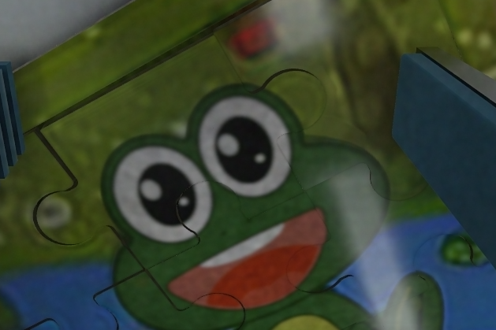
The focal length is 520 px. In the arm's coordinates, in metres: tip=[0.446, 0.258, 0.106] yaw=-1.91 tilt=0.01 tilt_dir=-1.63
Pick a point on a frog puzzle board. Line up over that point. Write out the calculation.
Frog puzzle board: at (162, 27)
Where the gripper would land: (207, 70)
Error right in the picture: about -0.010 m
Error up in the picture: about 0.009 m
Picture right, in the arm's axes = (cos(yaw), sin(yaw)) = (cos(-1.91), sin(-1.91)) = (-0.333, -0.943)
Picture up, in the arm's axes = (-sin(yaw), cos(yaw)) = (0.943, -0.333)
Move = error right * picture right + error up * picture up = -0.010 * (-0.333, -0.943) + 0.009 * (0.943, -0.333) = (0.012, 0.006) m
Target = tip + move = (0.446, 0.258) + (0.012, 0.006) = (0.458, 0.264) m
Length of the move = sqrt(0.012^2 + 0.006^2) = 0.013 m
Lined up before the move (within 0.02 m)? 0.013 < 0.02, so yes
